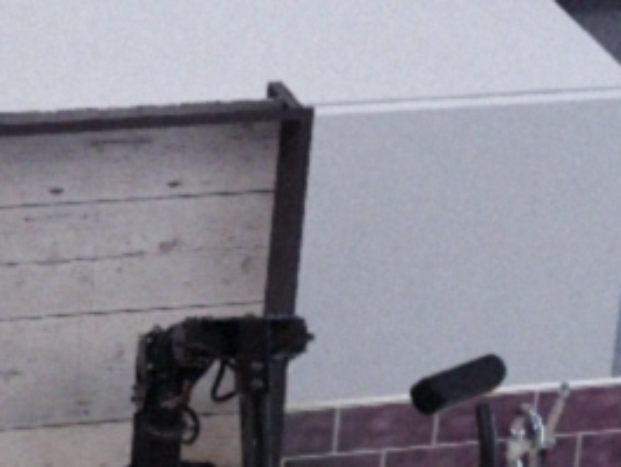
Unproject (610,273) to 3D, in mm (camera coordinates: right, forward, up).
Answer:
(315, 4901, -42)

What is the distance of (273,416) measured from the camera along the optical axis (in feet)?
13.462

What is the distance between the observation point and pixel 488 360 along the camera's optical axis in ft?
12.144

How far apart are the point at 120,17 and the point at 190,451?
0.857 m

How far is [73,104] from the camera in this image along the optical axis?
4.660 metres

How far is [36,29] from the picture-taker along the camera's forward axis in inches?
190.35

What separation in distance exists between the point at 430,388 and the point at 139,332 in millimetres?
489

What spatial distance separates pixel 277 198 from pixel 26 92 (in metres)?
0.682

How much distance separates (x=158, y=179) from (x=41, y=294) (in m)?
0.142

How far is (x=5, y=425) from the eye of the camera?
4070 millimetres

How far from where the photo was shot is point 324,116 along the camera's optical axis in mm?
4705

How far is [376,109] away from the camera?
4727mm

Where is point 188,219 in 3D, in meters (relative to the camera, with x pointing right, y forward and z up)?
(-0.106, 4.045, 0.012)

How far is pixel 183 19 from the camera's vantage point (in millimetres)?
4895

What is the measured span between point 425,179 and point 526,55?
20.2 cm

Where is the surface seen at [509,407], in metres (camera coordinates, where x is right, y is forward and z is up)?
(0.183, 4.285, -0.159)

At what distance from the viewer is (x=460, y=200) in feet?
15.752
